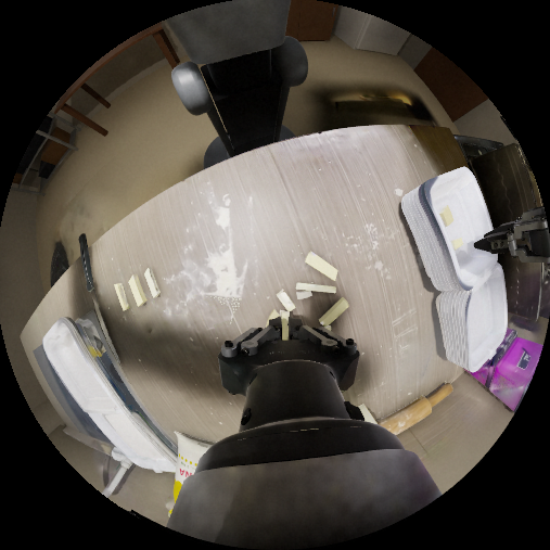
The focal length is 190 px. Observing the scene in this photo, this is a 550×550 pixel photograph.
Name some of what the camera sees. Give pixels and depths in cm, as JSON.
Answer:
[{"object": "pale yellow rectangular stick", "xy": [342, 302], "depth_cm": 24.9}, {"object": "wooden rolling pin", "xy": [406, 413], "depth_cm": 25.4}]

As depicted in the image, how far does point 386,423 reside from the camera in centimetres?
25.8

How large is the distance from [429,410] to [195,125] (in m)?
1.914

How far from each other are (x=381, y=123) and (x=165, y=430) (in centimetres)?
212.9

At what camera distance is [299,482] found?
0.019 meters

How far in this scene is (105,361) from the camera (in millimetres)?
431

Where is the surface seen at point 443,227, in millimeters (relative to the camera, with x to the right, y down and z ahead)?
(208, -59, 168)

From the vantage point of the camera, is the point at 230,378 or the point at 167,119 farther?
the point at 167,119

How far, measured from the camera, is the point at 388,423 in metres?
0.256

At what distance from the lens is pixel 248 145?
1.876 feet

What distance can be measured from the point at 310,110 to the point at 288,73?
47.60 inches

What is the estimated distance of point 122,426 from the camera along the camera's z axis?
11.04 inches

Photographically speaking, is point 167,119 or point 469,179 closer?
point 469,179

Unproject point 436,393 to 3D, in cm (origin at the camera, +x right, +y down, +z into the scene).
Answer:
(36.0, 26.2, 25.9)

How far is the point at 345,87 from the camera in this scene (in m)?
1.023

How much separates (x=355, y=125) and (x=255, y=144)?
1091mm

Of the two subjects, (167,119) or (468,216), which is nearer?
(468,216)

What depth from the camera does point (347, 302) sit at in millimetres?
259
